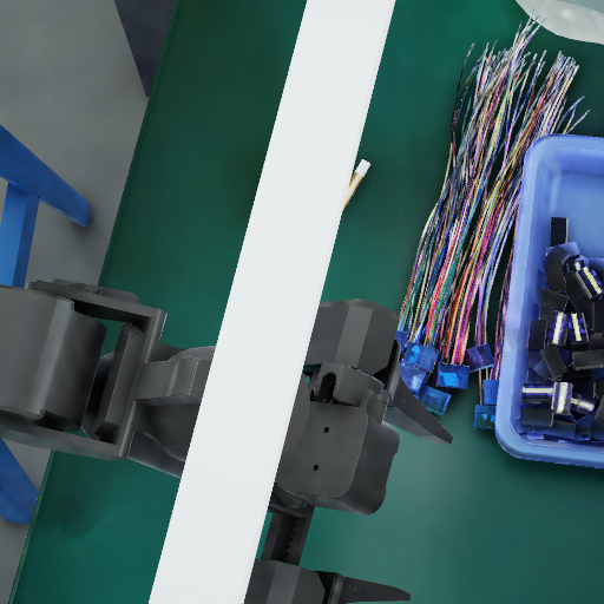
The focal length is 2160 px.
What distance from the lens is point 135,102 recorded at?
2376mm

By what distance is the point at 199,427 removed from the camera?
808 mm

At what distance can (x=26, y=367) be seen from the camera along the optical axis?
1044 mm

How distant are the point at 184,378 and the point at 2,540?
128.8cm

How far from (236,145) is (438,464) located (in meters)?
0.275

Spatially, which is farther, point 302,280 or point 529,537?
point 529,537

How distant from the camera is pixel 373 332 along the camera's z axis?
1.149m

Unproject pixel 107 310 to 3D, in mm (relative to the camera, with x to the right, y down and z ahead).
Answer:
(-96, 4, 1069)

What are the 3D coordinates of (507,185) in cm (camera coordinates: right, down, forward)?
(14.6, -8.2, 153.4)

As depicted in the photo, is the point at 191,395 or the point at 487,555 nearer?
the point at 191,395

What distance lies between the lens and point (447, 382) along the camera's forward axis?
4.899ft

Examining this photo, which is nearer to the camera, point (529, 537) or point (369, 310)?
point (369, 310)

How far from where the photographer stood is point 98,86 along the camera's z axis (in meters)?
2.383

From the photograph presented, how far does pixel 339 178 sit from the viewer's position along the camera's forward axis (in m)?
0.831

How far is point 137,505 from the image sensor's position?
4.915ft

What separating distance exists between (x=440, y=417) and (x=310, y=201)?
2.266 feet

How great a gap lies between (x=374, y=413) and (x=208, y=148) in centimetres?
51.9

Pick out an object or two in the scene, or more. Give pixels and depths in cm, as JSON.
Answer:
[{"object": "black connector housing", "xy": [558, 425], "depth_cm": 146.9}, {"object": "wire harness", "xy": [445, 376], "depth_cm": 149.3}]
